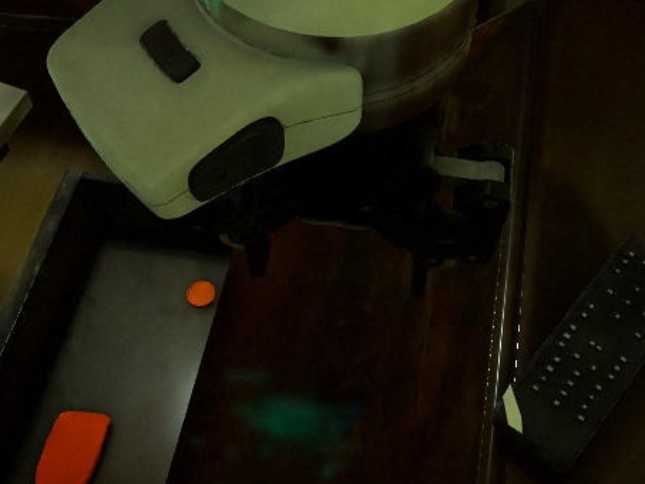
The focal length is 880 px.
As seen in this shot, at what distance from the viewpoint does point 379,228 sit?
37.0 cm

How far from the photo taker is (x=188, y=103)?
0.801 ft

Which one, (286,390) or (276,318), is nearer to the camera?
(286,390)

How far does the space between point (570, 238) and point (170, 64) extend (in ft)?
1.308

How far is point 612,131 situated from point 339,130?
0.427 meters

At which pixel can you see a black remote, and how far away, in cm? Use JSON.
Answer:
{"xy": [644, 278], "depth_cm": 53.6}

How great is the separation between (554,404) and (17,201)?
5.265ft

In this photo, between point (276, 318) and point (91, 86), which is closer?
point (91, 86)

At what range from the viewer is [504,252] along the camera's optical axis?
22.90 inches

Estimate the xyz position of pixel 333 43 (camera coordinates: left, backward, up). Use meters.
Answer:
(-0.003, -0.234, 0.053)

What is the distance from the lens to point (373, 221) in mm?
365

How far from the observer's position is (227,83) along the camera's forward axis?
0.243 m

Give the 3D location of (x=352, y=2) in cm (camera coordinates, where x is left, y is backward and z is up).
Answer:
(-0.8, -22.3, 6.1)

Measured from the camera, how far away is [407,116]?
0.889 ft

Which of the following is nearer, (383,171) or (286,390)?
(383,171)

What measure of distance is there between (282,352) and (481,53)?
0.957ft

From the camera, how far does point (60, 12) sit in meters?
1.579

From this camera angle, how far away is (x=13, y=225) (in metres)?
1.859
